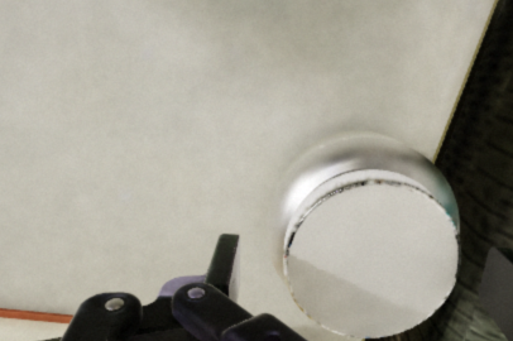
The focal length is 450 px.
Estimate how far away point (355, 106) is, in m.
0.20
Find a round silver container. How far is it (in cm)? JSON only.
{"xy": [354, 248], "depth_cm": 15.8}
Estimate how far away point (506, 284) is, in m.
0.15
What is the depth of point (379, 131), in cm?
20.7
